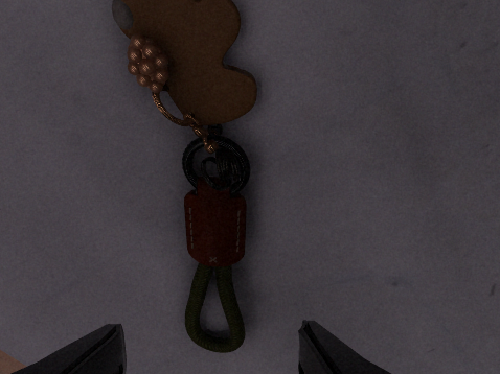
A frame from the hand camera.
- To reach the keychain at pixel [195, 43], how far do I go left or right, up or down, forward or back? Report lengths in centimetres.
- 0.7 centimetres to the left / 8.0 centimetres up / 5.0 centimetres forward
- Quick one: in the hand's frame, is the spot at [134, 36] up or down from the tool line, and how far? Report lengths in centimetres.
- 8.2 centimetres up
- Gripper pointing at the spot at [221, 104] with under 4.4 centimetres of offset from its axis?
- No
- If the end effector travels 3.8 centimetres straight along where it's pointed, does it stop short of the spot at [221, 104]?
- Yes
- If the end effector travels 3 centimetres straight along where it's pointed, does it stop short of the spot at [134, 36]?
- Yes
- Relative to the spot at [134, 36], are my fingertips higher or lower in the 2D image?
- Lower
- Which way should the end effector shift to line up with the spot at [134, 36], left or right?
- Left
